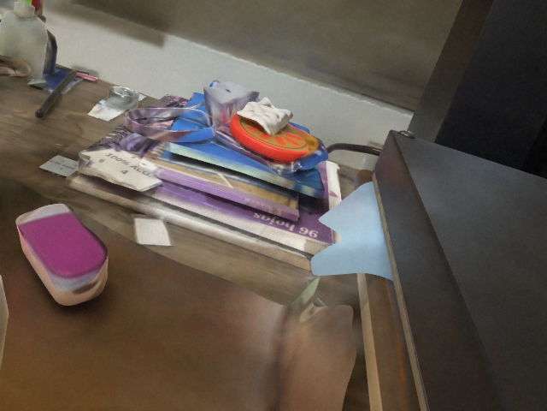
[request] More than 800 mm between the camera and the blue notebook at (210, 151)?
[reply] No.
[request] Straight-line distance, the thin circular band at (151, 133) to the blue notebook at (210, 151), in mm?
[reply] 48 mm.
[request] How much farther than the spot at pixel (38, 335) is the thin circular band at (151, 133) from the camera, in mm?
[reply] 140 mm.
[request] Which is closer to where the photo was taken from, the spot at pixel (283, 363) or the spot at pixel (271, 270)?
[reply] The spot at pixel (283, 363).
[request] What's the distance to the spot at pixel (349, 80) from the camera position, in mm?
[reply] 861 mm.
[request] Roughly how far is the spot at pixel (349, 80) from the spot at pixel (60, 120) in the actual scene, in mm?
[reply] 536 mm.
